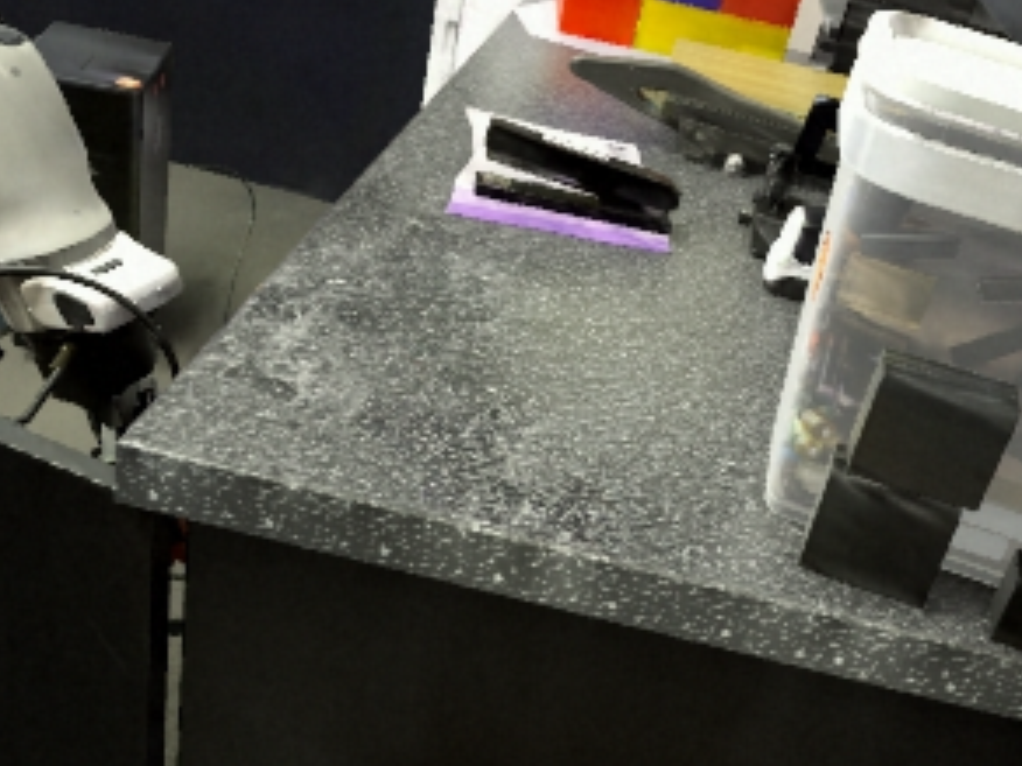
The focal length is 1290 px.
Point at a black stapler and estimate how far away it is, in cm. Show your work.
Position in the image: (509, 141)
Opposite edges: (486, 156), (673, 209)
Span in pixels = √((673 − 486)² + (209 − 156)²) = 194 px
Actual span ≈ 15.9 cm
Depth = focal length × actual span / span in pixels = 1290 × 15.9 / 194 = 105.7 cm
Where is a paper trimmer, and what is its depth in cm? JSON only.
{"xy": [719, 117], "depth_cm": 125.6}
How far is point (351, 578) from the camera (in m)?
0.698
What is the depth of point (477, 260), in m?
0.946
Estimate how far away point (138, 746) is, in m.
0.771
